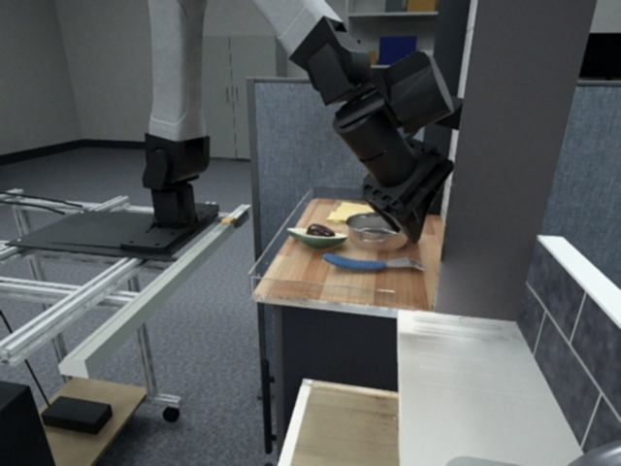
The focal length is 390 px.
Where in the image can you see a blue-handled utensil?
[408, 262]

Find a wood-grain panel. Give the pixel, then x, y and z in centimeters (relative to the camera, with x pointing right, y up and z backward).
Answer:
(297, 413), at (-1.5, -20.4, -44.0)

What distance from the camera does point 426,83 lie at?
379 millimetres

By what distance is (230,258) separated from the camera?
1926 millimetres

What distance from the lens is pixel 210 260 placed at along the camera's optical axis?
1.904 m

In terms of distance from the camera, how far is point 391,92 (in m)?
0.401

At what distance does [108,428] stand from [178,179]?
674 millimetres

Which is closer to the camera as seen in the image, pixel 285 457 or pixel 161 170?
pixel 285 457

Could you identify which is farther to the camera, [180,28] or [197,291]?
[197,291]

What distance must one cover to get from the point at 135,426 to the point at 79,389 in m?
0.172

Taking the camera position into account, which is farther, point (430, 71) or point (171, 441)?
point (171, 441)

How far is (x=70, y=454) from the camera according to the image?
2.707ft

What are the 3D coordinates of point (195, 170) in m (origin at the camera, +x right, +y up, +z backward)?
(-0.172, 0.093, -0.581)

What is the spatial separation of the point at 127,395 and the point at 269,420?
1.945 feet

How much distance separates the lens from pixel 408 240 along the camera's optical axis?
609mm

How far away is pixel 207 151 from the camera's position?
0.589 metres

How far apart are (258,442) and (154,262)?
24.34 inches

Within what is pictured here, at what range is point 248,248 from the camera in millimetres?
2049

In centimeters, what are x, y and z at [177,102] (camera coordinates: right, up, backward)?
(-17.8, 17.4, -51.8)
